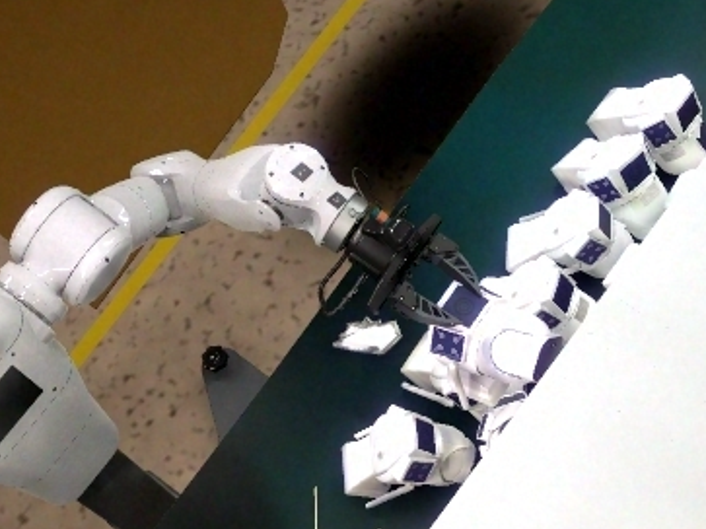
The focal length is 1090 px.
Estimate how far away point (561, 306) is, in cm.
156.9
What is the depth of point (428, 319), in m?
1.329
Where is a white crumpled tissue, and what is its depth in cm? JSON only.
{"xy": [370, 343], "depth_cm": 176.0}
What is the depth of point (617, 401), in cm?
105.3
